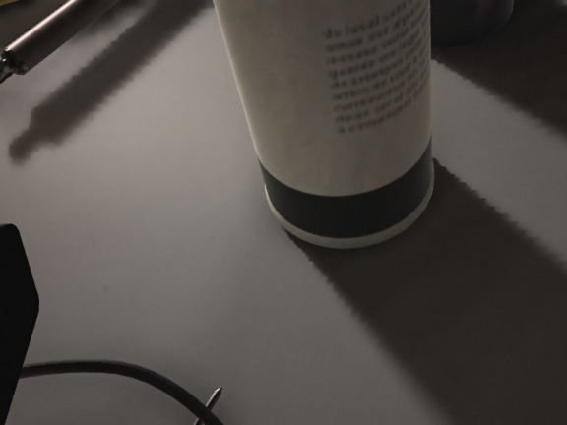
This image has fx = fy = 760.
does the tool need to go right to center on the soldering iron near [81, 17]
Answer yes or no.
No.
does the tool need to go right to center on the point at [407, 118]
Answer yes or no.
Yes.
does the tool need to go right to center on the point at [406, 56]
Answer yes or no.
Yes.
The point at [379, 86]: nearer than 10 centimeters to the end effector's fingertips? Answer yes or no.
Yes.
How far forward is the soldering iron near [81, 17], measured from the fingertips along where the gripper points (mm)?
194
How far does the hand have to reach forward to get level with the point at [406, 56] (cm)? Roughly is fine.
9
